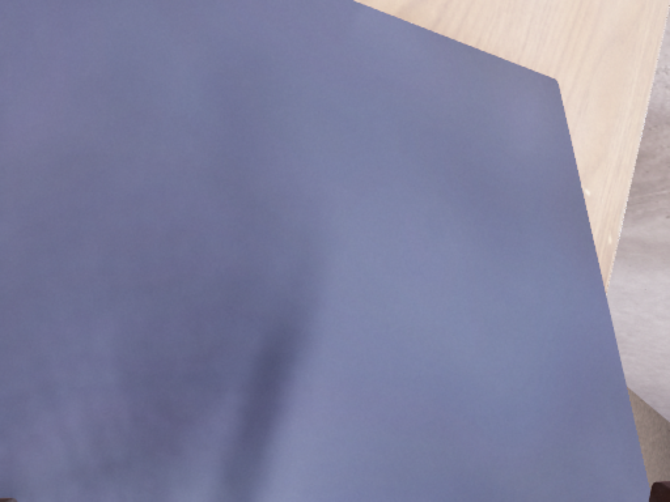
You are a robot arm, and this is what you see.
What margin of depth does the point at [569, 181] have over the point at [467, 136], in millimeters?
42

What margin of depth does the point at [577, 337] have over the point at [114, 374], in millimeters?
125

What margin of depth does the point at [560, 429] have over the point at [475, 486], in millimeters?
37

how far away is the point at [11, 420] from the camera in this shot
[millimeters]
136

